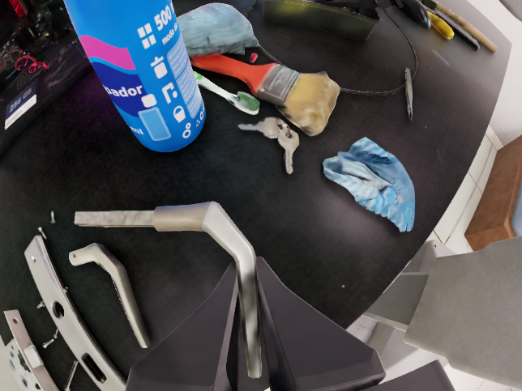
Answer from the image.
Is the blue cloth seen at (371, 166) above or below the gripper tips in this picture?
above

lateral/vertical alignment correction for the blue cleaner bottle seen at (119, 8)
left: 2 inches, up: 5 inches

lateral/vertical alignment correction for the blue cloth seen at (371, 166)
right: 4 inches, up: 1 inch

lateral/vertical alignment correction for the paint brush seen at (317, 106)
right: 3 inches, up: 3 inches

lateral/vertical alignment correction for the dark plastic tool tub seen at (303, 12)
right: 3 inches, up: 7 inches

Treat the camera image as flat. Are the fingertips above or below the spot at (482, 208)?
below

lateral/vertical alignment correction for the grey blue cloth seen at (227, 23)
left: 1 inch, up: 6 inches

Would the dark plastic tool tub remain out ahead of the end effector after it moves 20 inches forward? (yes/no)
no

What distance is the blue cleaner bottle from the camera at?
3 inches

